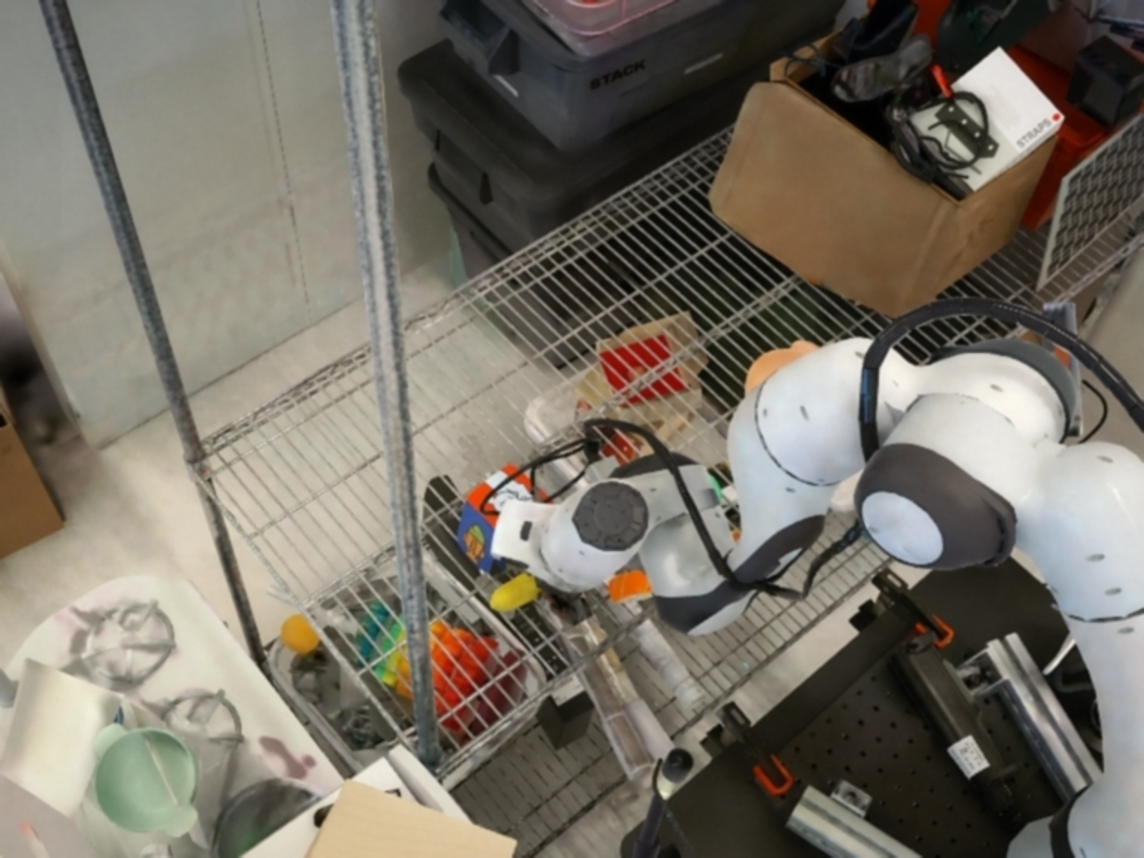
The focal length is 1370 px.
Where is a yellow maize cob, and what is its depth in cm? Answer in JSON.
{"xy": [519, 589], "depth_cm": 160.6}
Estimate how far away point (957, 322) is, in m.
2.39
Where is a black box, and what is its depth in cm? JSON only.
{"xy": [1117, 91], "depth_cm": 178.8}
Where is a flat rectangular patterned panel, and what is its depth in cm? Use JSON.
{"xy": [1117, 157], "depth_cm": 190.1}
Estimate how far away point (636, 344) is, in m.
2.05
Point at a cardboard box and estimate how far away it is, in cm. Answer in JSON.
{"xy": [805, 221], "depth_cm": 190.4}
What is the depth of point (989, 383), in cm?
104.8
